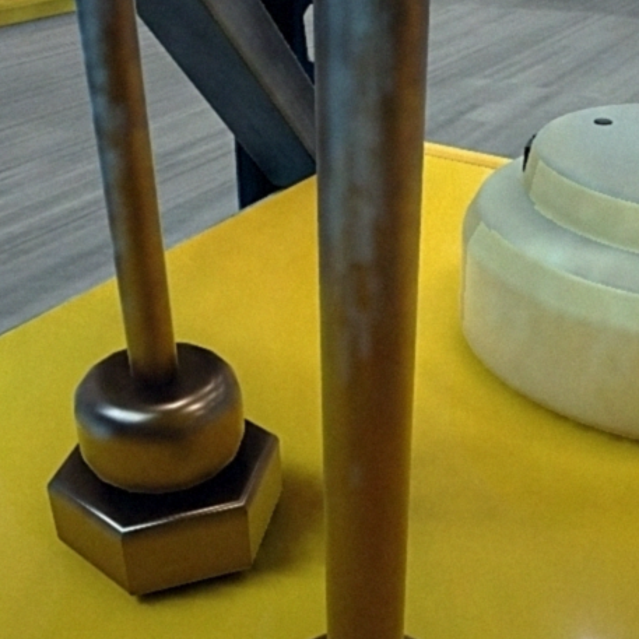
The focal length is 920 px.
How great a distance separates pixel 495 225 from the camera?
7.41 inches

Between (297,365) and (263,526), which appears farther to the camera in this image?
(297,365)

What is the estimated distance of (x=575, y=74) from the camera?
1315 millimetres

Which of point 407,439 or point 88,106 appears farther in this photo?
point 88,106

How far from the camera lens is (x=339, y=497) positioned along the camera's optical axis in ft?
0.235

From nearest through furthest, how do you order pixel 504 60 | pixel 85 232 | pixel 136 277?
pixel 136 277, pixel 85 232, pixel 504 60

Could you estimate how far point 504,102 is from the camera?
1188 millimetres

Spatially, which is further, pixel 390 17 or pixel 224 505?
pixel 224 505

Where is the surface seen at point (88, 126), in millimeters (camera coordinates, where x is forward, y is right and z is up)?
(1094, -268, 224)

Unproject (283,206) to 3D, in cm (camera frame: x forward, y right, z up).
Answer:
(28.0, -1.1, 3.4)

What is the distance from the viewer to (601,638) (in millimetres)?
133

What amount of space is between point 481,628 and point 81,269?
0.667 meters

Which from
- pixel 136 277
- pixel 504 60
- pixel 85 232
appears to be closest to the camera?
pixel 136 277

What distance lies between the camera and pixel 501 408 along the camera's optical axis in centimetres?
18.5

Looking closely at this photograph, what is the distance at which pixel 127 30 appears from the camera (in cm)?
11.5

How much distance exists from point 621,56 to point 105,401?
4.699 ft

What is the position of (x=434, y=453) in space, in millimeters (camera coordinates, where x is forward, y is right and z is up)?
(173, 22, -26)

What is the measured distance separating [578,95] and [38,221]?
734 mm

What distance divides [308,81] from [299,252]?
0.253ft

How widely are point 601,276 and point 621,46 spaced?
1.440 metres

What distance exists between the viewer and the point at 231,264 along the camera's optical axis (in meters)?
0.245

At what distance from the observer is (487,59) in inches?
54.79
